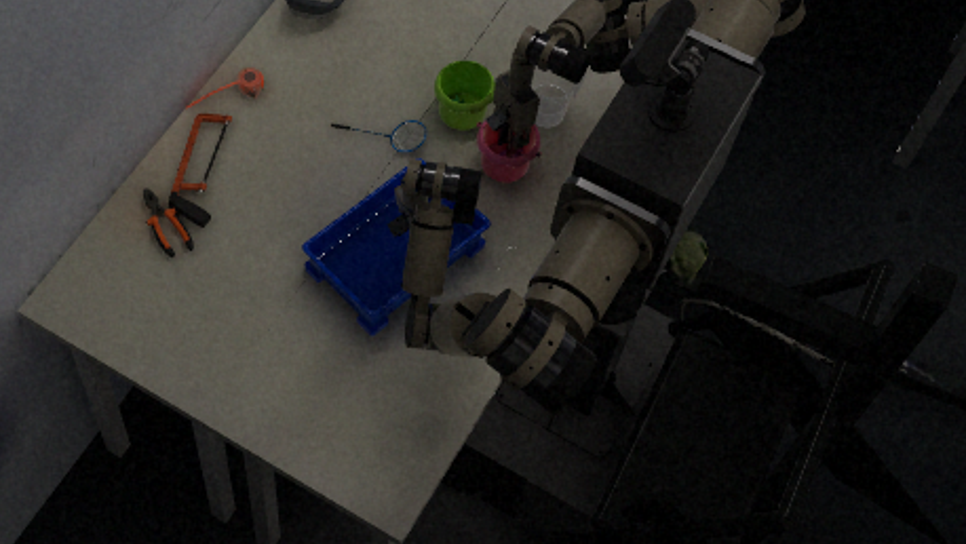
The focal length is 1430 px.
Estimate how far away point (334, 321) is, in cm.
259.6
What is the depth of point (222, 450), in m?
2.881
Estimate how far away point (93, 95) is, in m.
2.506
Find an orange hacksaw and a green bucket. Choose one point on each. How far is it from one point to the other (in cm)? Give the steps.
Orange hacksaw: at (188, 211), depth ≈ 269.1 cm
Green bucket: at (475, 87), depth ≈ 283.1 cm
Gap across the image ≈ 60.8 cm
Depth gap = 283.1 - 269.1 = 14.0 cm
Distance = √(gap across the image² + depth gap²) = √(60.8² + 14.0²) = 62.4 cm
